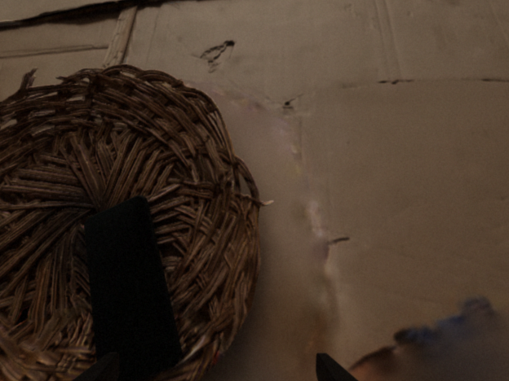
Question: Should you shift left or right to be lined up with the black phone at column 146, row 349? Answer in a sentence.
Answer: Pretty sure it's left.

Question: Should you shift left or right to be lined up with the surface at column 371, row 107? Answer in a sentence.
Answer: Pretty sure it's right.

Question: Should you shift left or right to be lined up with the surface at column 118, row 164? Answer in a sentence.
Answer: Pretty sure it's left.

Question: Should you shift left or right to be lined up with the surface at column 326, row 137? Answer in a sentence.
Answer: Pretty sure it's right.

Question: Project the fingertip-to-surface at column 118, row 164 vector onto the approach axis: how long is it? I need it in mm. Tell me briefly.
Answer: Approx. 186 millimeters.

Question: would 200 millimeters of forward travel leave the gripper short of the black phone at column 146, row 349
Return a boolean.
Answer: False

Question: After a 400 millimeters push forward along its pointing axis, is the end effector still shy of the surface at column 326, row 137? Return a boolean.
Answer: False

